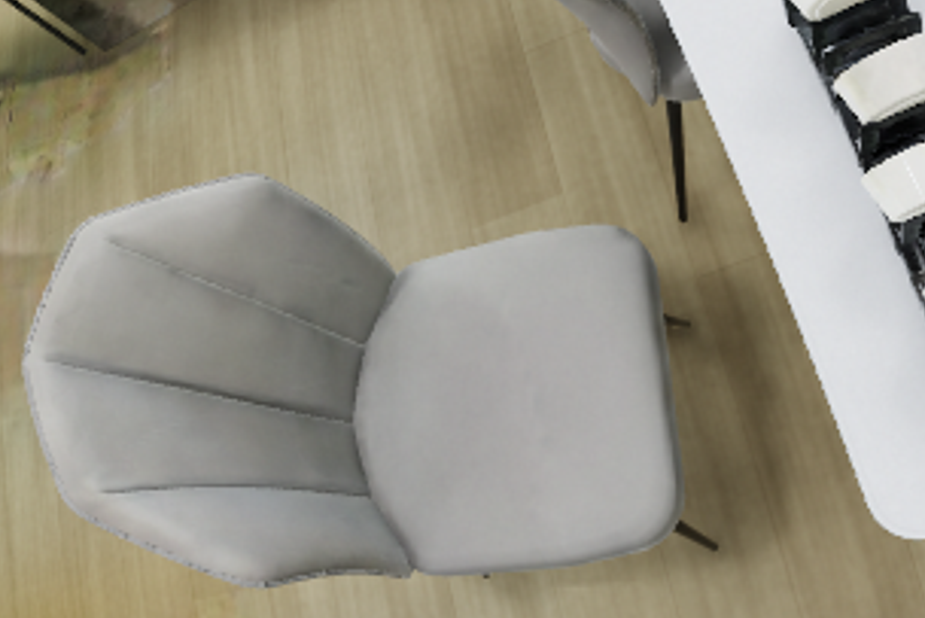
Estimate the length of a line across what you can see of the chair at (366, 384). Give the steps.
Real span ≈ 42.6 cm
Edge pixels: (360, 235), (374, 575)
Apparent span = √((374 - 360)² + (575 - 235)²) = 340 px
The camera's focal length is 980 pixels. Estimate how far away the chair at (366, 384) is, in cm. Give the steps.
Distance from the camera = focal length × real span / apparent span = 980 × 42.6 / 340 = 122.8 cm
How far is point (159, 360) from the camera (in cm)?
103.4
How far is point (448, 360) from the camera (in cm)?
123.9
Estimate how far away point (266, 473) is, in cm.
107.8
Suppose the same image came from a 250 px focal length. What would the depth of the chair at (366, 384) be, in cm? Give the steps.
Distance from the camera = focal length × real span / apparent span = 250 × 42.6 / 340 = 31.3 cm
